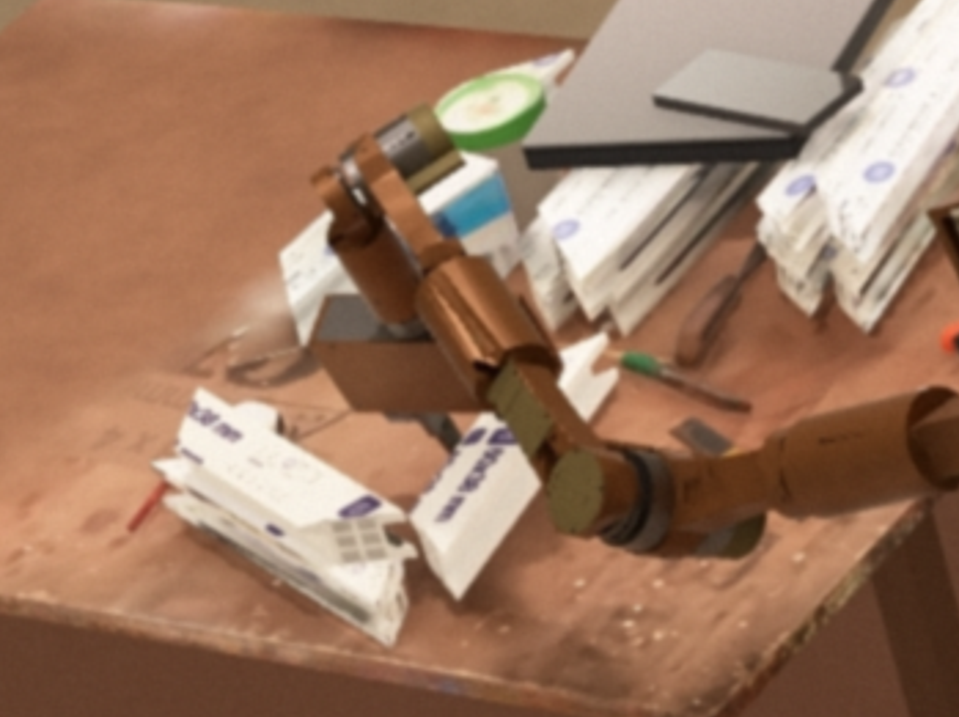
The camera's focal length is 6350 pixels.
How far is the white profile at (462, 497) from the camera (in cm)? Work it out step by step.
Actual size ≈ 6.6 cm
Endpoints: (434, 477), (507, 530)
Size in pixels = √((507 − 434)² + (530 − 477)²) = 90 px
Distance from the camera = focal length × actual size ÷ size in pixels = 6350 × 6.6 ÷ 90 = 465.7 cm
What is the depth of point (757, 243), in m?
4.719
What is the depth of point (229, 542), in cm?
455.5
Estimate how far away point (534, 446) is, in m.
4.104
